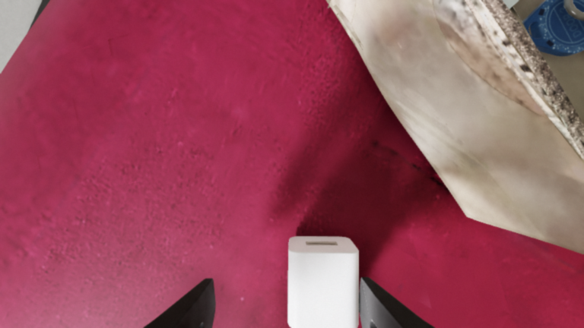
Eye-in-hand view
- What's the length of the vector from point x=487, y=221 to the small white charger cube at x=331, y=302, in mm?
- Approx. 70 millimetres
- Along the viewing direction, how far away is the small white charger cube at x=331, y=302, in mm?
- Approx. 105 millimetres
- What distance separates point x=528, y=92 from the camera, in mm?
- Approx. 63 millimetres
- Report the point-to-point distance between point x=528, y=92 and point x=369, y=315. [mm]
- Approx. 79 millimetres
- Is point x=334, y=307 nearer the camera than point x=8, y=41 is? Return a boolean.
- True
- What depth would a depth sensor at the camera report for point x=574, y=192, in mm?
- Approx. 69 millimetres
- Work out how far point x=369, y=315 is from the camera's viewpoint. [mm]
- Approx. 96 millimetres
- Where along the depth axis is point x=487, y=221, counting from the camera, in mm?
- Approx. 114 millimetres
